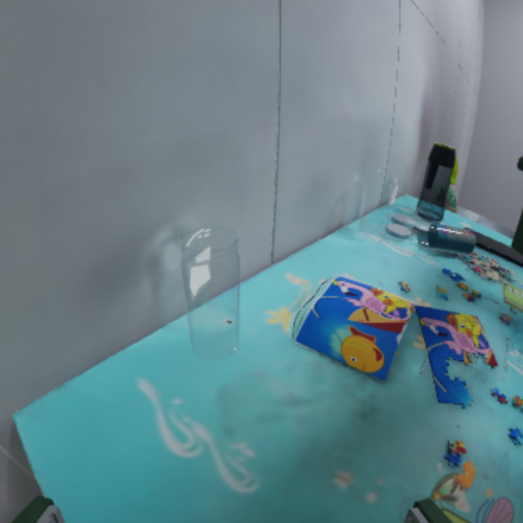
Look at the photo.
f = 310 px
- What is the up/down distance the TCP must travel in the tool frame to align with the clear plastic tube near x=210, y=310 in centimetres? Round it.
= up: 4
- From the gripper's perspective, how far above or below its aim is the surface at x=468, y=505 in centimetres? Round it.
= down: 11
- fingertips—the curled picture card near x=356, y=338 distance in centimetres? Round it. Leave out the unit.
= 25
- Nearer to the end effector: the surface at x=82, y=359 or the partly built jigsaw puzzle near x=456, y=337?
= surface at x=82, y=359
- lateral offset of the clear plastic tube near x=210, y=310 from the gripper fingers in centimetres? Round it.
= left: 2
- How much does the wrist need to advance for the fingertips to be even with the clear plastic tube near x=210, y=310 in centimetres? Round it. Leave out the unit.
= 18
